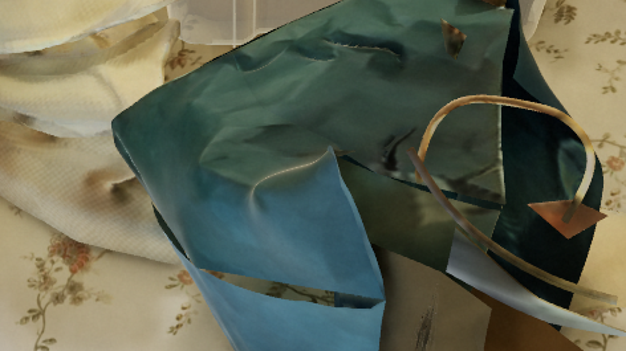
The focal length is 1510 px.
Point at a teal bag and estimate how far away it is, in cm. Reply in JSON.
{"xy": [483, 196], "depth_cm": 95.1}
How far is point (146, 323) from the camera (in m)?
1.162
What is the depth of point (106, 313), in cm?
117.5
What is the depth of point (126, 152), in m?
1.058
